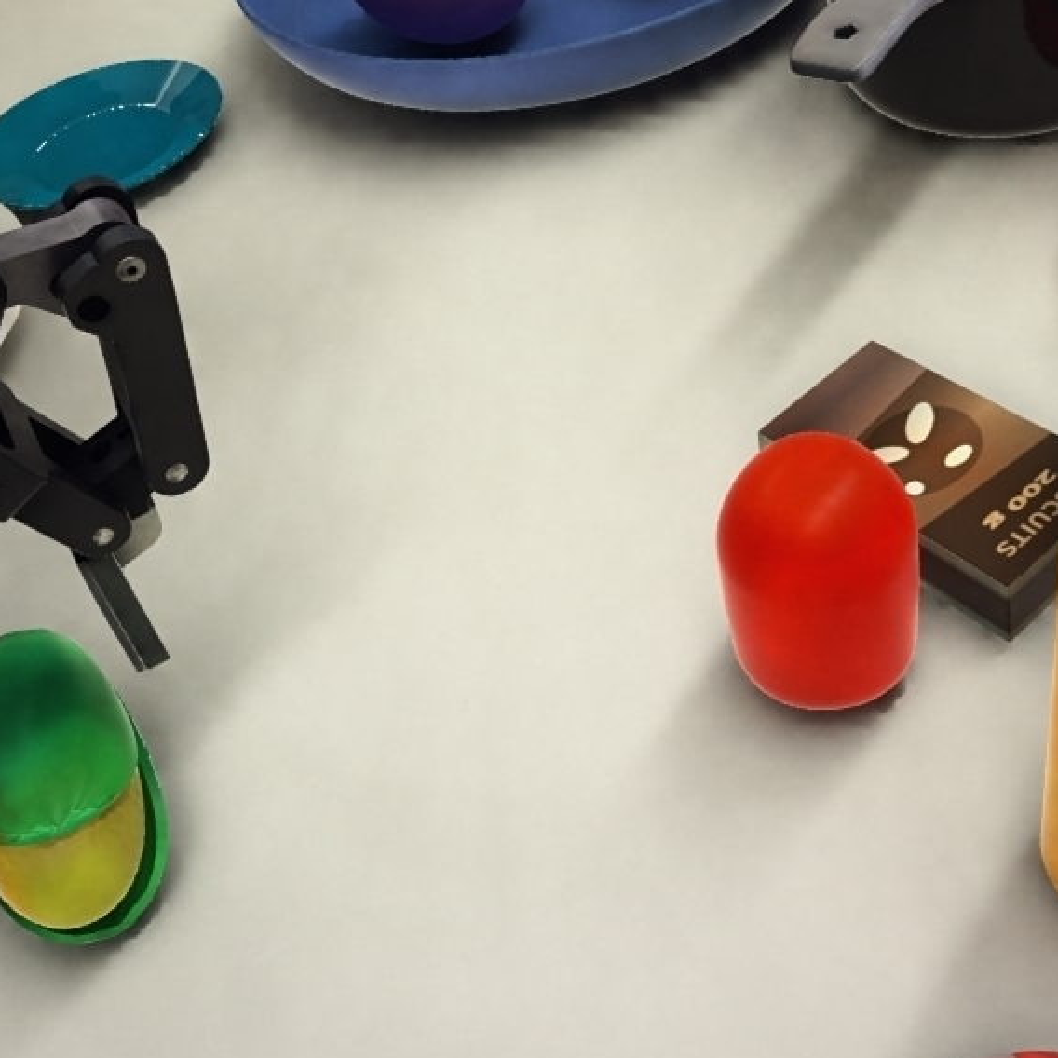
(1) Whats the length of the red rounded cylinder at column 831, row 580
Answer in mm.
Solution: 61 mm
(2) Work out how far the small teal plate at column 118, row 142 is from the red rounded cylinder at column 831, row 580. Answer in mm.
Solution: 382 mm
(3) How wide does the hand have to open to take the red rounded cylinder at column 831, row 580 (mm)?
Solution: 40 mm
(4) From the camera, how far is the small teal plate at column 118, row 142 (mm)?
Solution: 573 mm
